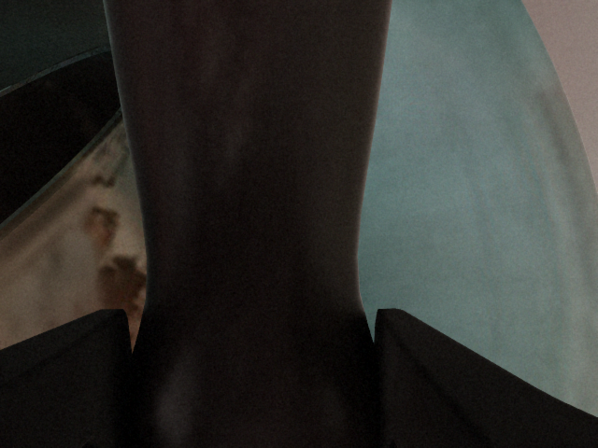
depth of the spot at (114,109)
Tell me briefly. About 36.9 cm.
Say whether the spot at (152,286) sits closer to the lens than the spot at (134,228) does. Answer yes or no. Yes.
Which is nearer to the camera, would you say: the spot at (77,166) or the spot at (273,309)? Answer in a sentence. Pretty sure it's the spot at (273,309).
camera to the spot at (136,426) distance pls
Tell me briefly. Estimated at 7.1 cm.
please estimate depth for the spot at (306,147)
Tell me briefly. About 6.5 cm.
